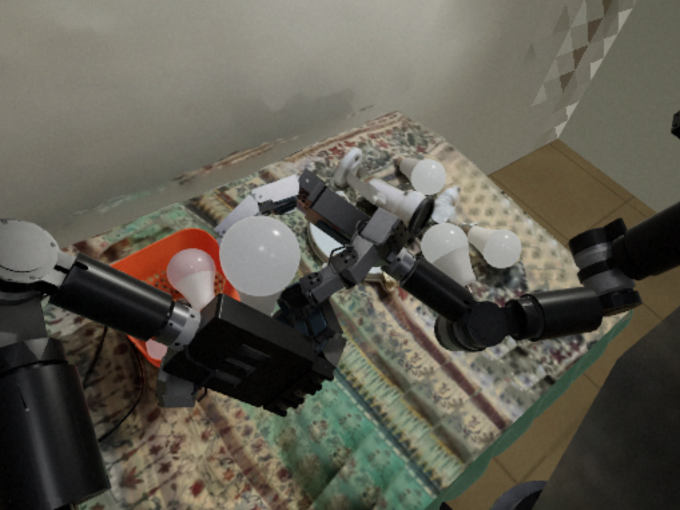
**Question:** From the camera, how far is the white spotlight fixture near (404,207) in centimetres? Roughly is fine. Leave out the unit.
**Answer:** 112

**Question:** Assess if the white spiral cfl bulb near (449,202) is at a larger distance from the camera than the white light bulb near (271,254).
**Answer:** yes

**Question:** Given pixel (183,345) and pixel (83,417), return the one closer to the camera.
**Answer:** pixel (83,417)

